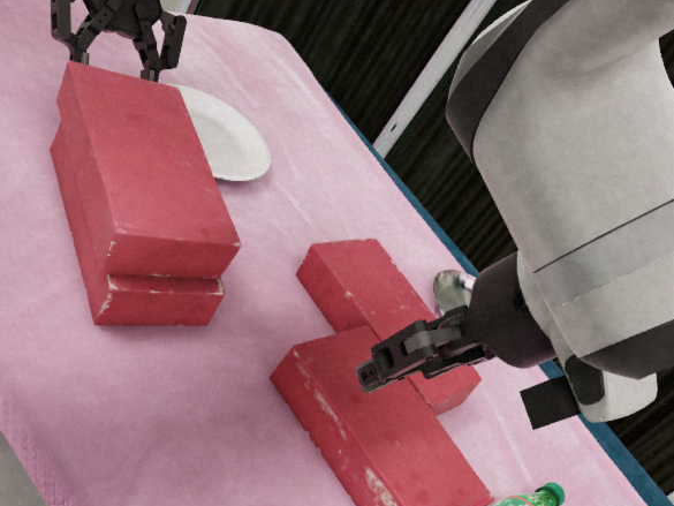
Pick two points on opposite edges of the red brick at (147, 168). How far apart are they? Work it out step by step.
Actual span ≈ 12.8 cm
Endpoints: (78, 186), (204, 154)
Span in pixels = sqrt((204 - 78)^2 + (186 - 154)^2) = 130 px
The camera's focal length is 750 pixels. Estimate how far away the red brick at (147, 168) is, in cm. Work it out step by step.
Distance = focal length * actual span / span in pixels = 750 * 12.8 / 130 = 73.8 cm
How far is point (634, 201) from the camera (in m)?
0.31
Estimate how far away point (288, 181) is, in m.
1.04
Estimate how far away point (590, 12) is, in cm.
25.1
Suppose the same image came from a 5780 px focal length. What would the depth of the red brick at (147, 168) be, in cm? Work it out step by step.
Distance = focal length * actual span / span in pixels = 5780 * 12.8 / 130 = 569.1 cm
